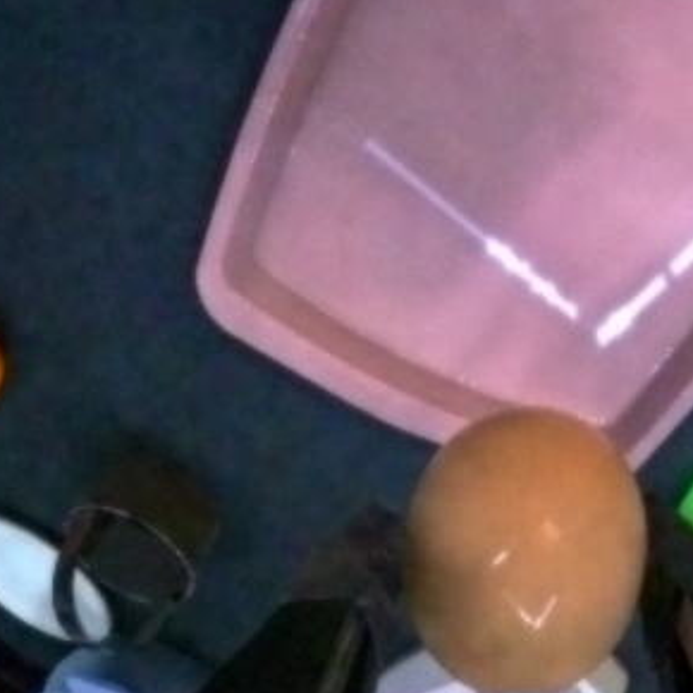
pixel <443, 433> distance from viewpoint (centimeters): 20.4
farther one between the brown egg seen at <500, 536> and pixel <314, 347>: pixel <314, 347>
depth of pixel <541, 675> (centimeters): 9.4
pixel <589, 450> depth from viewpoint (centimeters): 9.2
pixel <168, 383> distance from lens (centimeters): 23.6
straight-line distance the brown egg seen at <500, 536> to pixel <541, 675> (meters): 0.028
